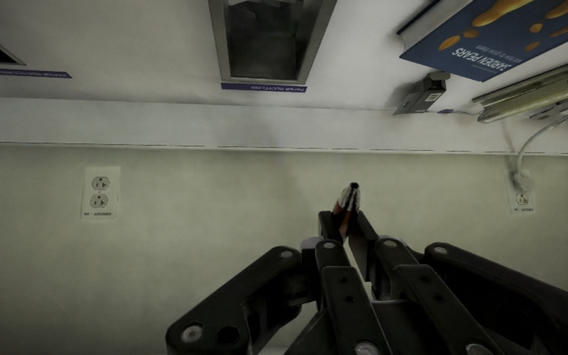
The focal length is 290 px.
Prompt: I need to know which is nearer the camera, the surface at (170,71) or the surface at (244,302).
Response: the surface at (244,302)

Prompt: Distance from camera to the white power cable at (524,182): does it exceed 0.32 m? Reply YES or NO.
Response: YES

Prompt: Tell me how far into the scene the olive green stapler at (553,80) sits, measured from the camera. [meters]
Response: 0.553 m

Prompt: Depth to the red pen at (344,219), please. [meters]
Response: 0.143 m

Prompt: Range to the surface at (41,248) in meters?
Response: 0.607 m

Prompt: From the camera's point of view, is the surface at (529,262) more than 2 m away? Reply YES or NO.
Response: NO

